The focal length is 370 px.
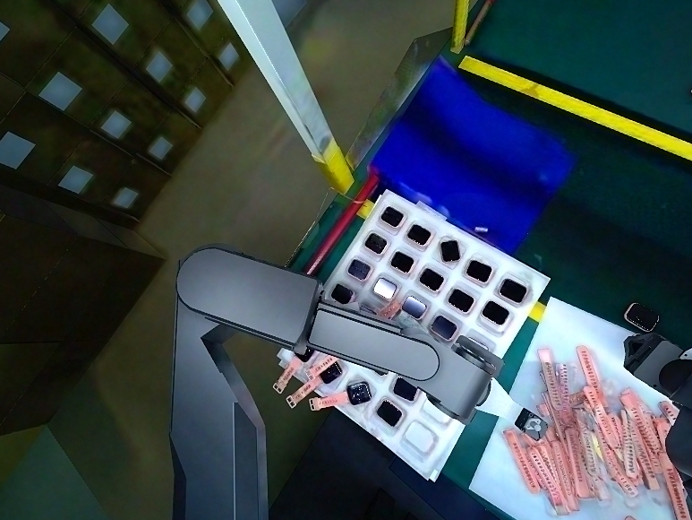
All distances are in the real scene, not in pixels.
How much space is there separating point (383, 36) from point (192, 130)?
3.296ft

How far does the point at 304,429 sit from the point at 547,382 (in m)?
0.987

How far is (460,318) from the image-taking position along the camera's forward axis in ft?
2.343

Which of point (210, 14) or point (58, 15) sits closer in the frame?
point (58, 15)

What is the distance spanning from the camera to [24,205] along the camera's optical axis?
3.687 feet

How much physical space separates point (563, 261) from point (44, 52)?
5.009ft

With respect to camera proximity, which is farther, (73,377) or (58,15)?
(73,377)

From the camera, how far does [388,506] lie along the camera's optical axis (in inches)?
41.52

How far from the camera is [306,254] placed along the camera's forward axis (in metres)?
0.836

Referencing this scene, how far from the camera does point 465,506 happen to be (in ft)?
2.705

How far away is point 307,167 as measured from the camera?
1.623 metres

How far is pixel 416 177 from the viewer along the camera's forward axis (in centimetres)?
81.9

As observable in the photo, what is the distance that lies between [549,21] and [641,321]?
660 mm

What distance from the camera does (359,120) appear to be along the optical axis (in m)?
1.616

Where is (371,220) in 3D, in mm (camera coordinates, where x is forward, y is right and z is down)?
(778, 52, -87)

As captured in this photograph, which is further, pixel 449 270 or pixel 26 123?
pixel 26 123

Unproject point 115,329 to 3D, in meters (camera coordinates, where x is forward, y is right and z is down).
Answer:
(1.645, -1.056, 0.310)
